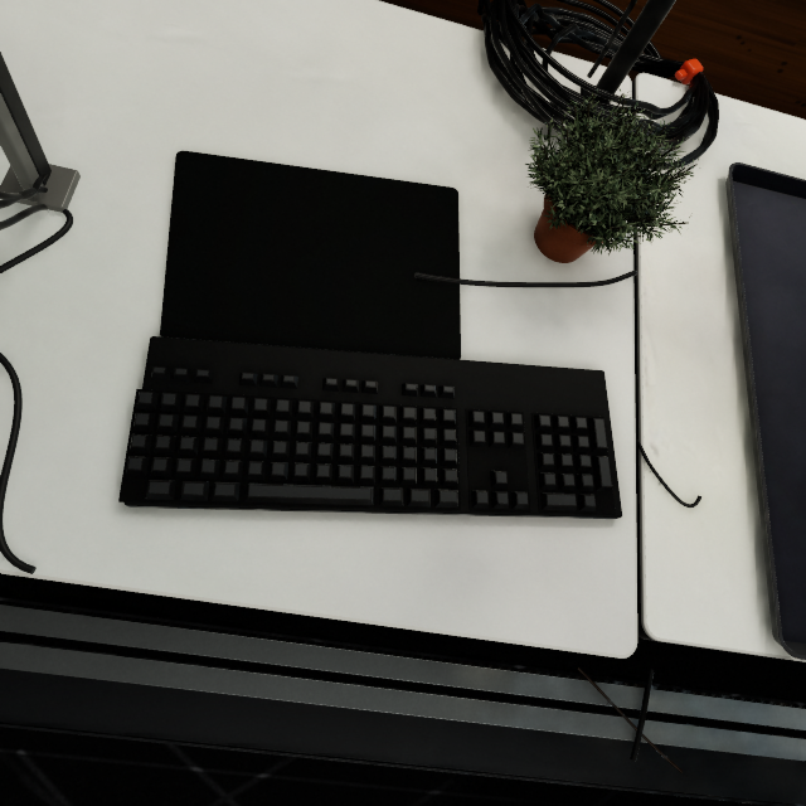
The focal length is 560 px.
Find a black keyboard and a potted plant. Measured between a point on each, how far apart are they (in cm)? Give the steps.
Black keyboard: pixel (215, 396), depth ~ 49.9 cm
Potted plant: pixel (587, 208), depth ~ 53.0 cm
Gap in the image plane ~ 38.5 cm
Depth gap = 53.0 - 49.9 = 3.1 cm
Total distance = sqrt(gap in the image plane**2 + depth gap**2) = sqrt(38.5**2 + 3.1**2) = 38.6 cm
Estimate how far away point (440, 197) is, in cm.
63.7
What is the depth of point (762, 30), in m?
1.466
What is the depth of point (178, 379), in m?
0.503
